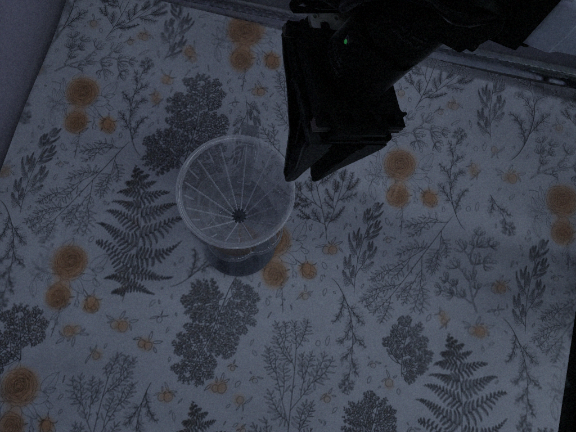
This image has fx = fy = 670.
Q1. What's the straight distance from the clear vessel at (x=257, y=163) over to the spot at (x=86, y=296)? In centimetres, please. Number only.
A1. 29.0

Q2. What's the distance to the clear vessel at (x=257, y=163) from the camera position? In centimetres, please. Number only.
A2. 62.4

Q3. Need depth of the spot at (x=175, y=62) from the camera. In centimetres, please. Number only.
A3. 85.8

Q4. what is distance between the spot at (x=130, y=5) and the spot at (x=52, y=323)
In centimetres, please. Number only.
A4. 41.9

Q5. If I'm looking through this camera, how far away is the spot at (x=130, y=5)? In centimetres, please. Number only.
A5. 87.7

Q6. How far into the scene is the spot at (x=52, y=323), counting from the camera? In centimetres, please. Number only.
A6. 76.4

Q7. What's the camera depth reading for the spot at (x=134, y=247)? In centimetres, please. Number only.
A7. 79.1

